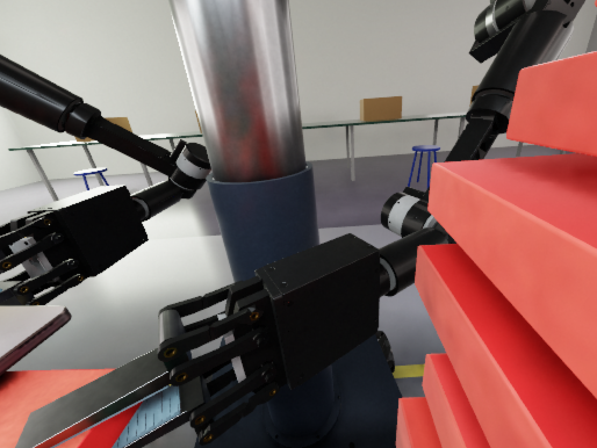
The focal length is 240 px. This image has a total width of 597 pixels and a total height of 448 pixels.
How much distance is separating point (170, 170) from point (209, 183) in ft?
0.645

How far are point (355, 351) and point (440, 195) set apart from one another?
2.391ft

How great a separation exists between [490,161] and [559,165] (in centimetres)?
2.1

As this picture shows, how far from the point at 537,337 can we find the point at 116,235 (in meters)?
0.440

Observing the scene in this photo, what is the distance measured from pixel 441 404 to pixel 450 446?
0.011 meters

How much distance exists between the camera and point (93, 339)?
4.274 ft

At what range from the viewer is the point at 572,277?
3.8cm

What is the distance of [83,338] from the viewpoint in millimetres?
1321

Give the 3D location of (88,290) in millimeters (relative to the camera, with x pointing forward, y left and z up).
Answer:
(1685, 1248, -395)

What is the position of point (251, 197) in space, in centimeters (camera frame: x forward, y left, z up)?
(31.4, 5.4, 3.5)

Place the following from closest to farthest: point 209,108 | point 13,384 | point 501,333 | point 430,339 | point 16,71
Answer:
point 501,333, point 13,384, point 209,108, point 16,71, point 430,339

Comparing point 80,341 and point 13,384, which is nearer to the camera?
point 13,384

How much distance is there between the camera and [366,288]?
20.0 cm

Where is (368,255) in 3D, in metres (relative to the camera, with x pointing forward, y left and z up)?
(0.188, -0.058, -0.025)

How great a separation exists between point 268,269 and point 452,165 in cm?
14.1

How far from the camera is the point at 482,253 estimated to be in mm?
66

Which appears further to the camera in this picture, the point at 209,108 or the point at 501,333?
the point at 209,108

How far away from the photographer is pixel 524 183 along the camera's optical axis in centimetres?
6.3

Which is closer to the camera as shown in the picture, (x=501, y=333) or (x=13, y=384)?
(x=501, y=333)

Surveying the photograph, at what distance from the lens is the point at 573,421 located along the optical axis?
1.63 inches

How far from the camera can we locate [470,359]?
0.064 metres

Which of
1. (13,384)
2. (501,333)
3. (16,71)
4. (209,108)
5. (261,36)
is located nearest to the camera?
(501,333)

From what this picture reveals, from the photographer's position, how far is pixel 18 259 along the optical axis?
0.275 meters
